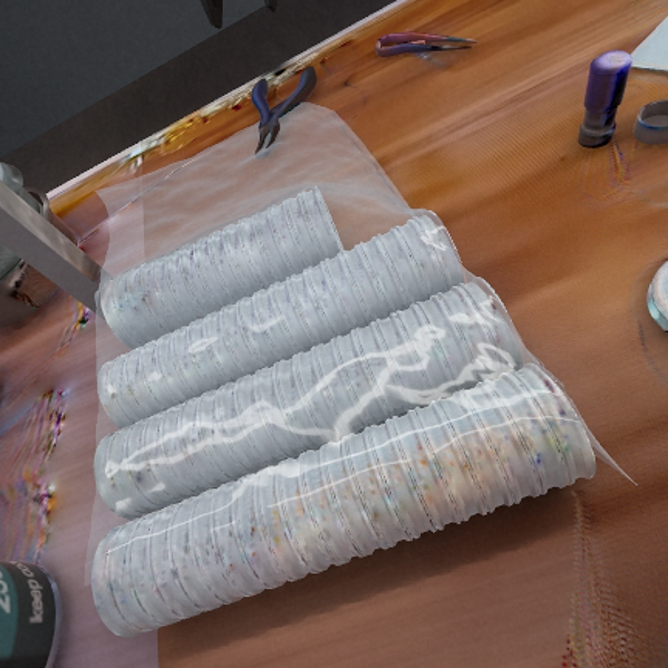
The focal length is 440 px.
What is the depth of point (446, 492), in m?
0.184
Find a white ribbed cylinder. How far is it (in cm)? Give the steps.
Position in the image: (444, 498)
Edges: (97, 609), (573, 443)
Apparent size = sqrt((573 - 97)^2 + (609 - 443)^2) = 504 px
Physical size ≈ 22.9 cm
Distance = focal length * physical size / apparent size = 440 * 22.9 / 504 = 20.0 cm
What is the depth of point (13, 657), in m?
0.235
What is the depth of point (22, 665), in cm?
23.9
